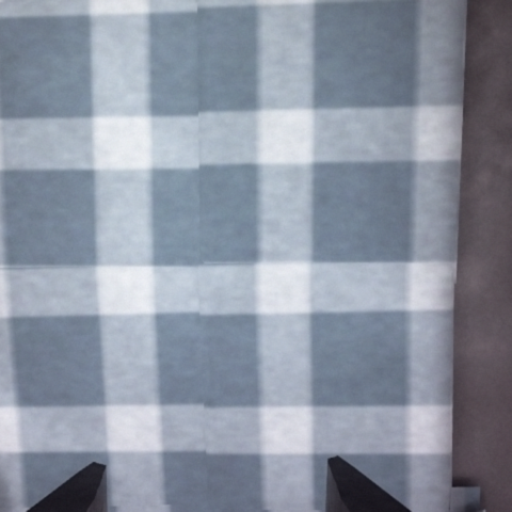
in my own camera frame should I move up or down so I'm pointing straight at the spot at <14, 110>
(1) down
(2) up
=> (2) up
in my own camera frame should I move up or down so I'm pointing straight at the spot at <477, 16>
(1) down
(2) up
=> (2) up
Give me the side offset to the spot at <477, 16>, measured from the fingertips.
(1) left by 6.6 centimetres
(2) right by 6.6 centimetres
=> (2) right by 6.6 centimetres
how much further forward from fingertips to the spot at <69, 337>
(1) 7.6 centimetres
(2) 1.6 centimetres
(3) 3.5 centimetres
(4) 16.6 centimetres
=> (1) 7.6 centimetres
